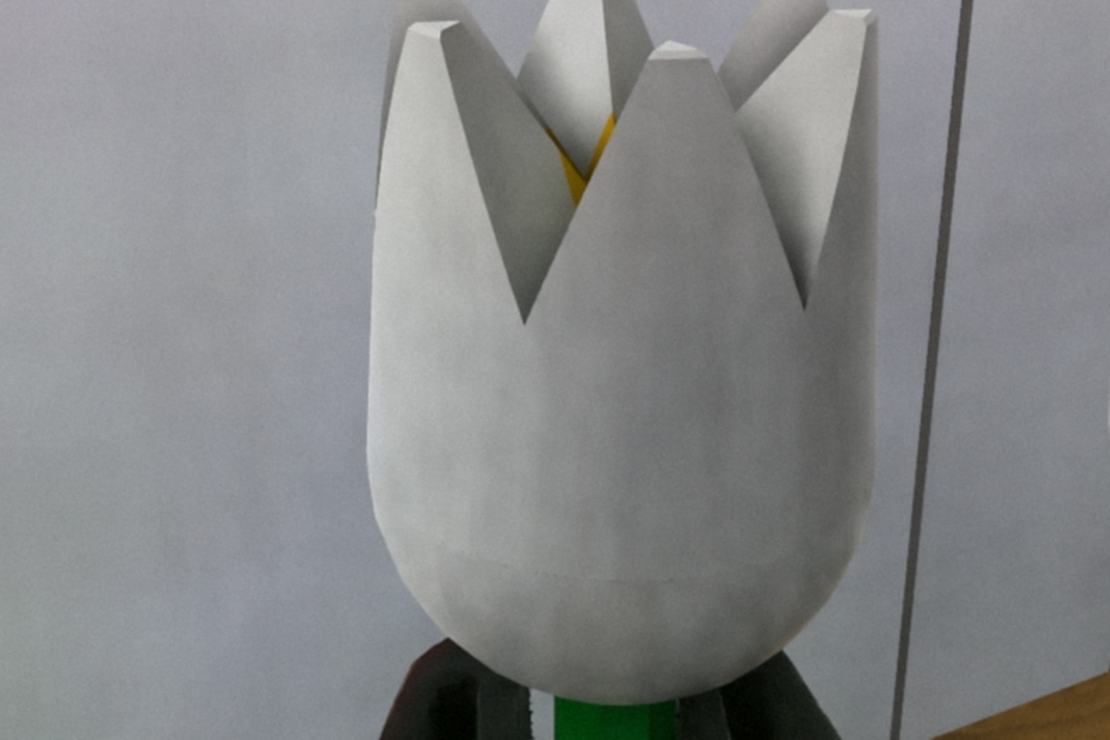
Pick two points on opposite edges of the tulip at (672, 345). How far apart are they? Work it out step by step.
Actual size ≈ 2.6 cm
Opposite edges: (370, 343), (877, 347)
Size in pixels = √((877 - 370)² + (347 - 343)²) = 507 px
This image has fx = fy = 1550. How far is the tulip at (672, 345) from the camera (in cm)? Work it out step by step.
Depth = focal length · actual size / size in pixels = 1550 · 2.6 / 507 = 7.9 cm
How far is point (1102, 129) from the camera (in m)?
0.412
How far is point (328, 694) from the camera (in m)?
0.392
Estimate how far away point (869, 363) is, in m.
0.081
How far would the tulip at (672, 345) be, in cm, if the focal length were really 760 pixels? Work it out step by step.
Depth = focal length · actual size / size in pixels = 760 · 2.6 / 507 = 3.9 cm
